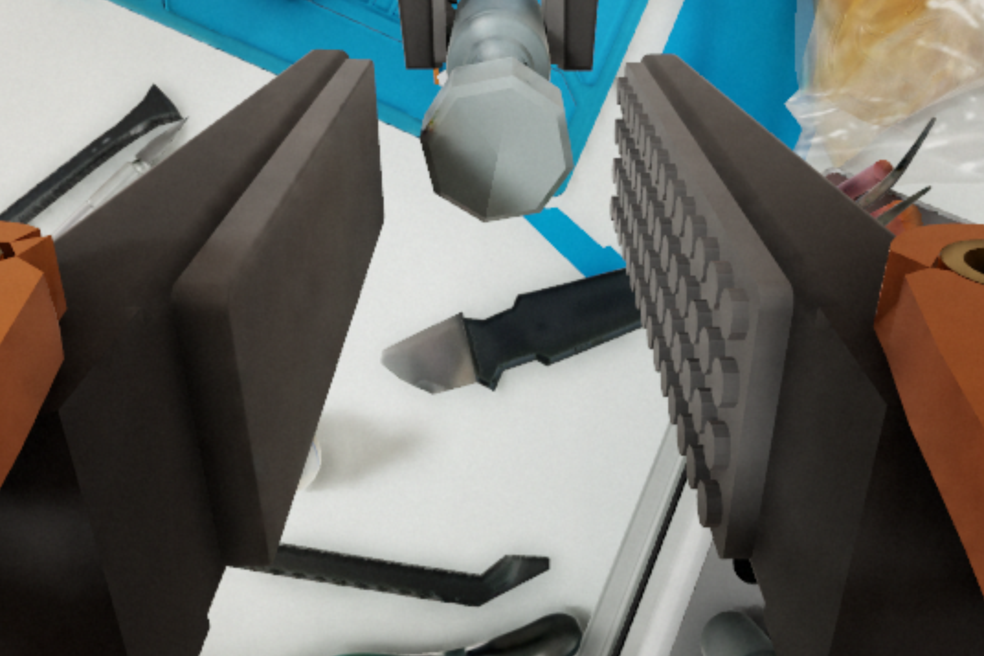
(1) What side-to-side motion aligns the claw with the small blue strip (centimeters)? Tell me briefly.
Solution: Looks like 2.3cm to the right.
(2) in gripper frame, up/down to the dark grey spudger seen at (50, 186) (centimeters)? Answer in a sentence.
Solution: It's 6.9cm down.
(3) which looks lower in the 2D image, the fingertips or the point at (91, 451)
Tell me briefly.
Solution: In the 2D image, the point at (91, 451) appears lower than the fingertips.
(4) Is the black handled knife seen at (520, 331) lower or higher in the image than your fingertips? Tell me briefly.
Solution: In the image, the black handled knife seen at (520, 331) appears lower than the fingertips.
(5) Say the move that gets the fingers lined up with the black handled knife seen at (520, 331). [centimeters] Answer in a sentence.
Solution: 0.4cm to the right and 11.6cm down should do it.
